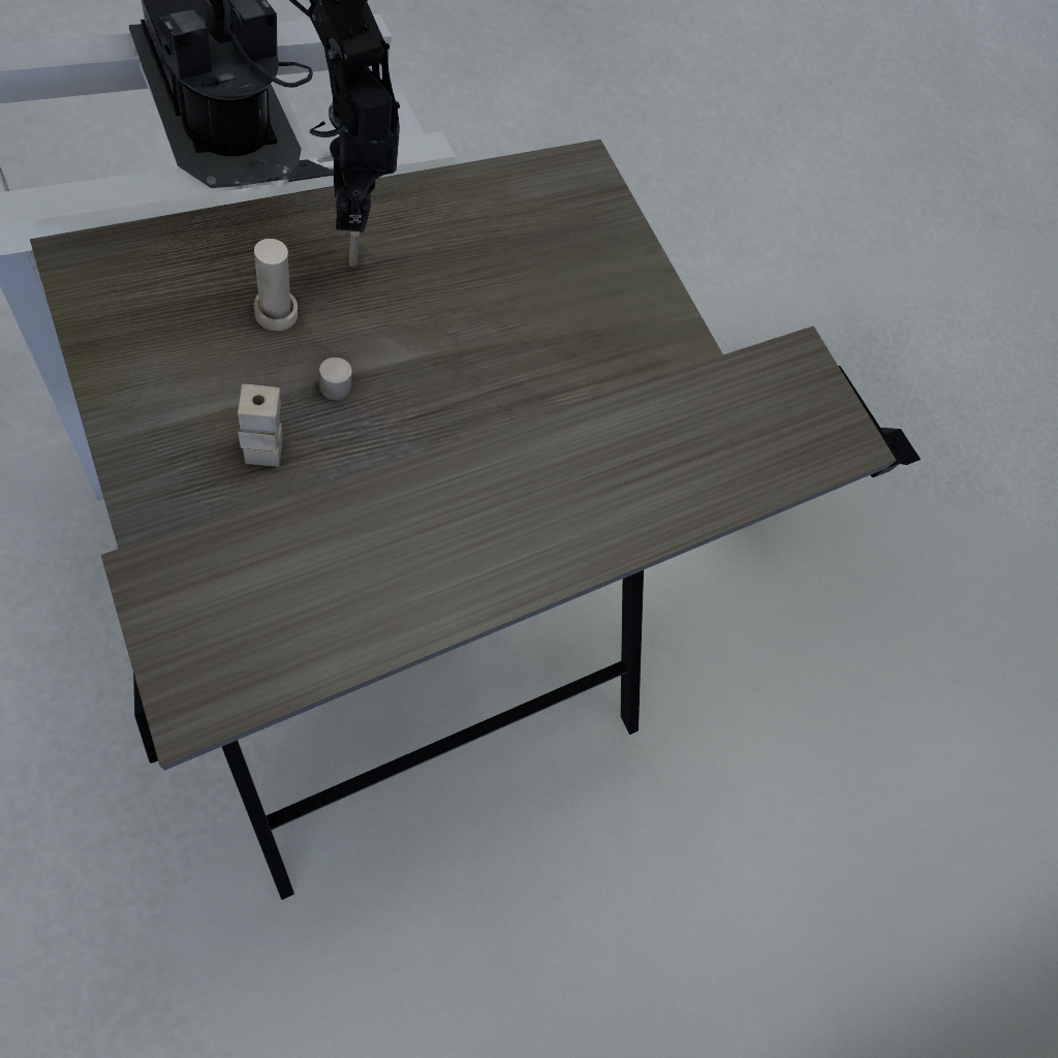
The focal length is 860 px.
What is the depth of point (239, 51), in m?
0.864
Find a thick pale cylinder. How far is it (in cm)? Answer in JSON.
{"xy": [278, 300], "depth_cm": 80.3}
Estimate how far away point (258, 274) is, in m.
0.776
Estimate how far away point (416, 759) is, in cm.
128.4
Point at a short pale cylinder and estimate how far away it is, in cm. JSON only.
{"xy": [334, 370], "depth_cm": 79.6}
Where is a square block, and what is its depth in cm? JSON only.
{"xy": [255, 413], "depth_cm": 70.0}
